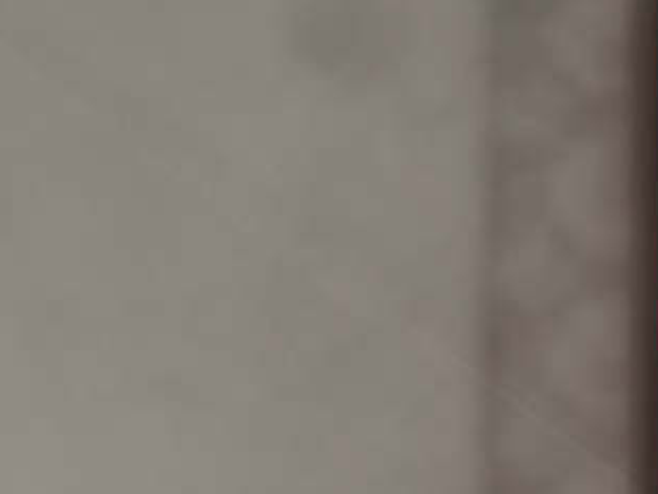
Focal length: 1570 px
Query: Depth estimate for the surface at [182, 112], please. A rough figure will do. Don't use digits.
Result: Thirty-six centimetres
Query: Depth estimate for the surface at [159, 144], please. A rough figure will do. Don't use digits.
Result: Thirty-six centimetres
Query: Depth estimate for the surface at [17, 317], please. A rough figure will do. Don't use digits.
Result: Thirty-five centimetres
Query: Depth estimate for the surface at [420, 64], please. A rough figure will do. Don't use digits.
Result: Thirty-seven centimetres
